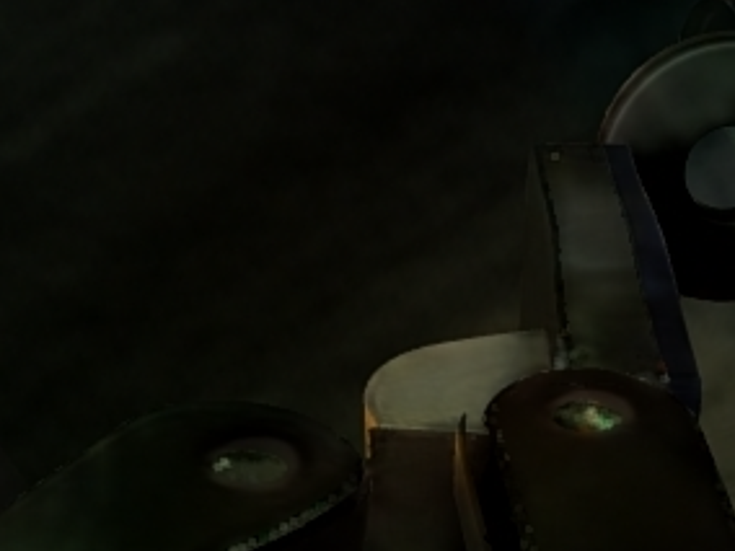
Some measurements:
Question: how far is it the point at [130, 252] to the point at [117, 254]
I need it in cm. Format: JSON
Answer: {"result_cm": 0.6}

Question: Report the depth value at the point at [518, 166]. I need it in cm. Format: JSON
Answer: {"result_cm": 111.2}

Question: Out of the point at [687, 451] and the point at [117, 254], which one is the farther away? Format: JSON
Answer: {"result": "point at [117, 254]"}

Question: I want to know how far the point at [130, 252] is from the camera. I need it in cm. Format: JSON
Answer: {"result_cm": 111.5}

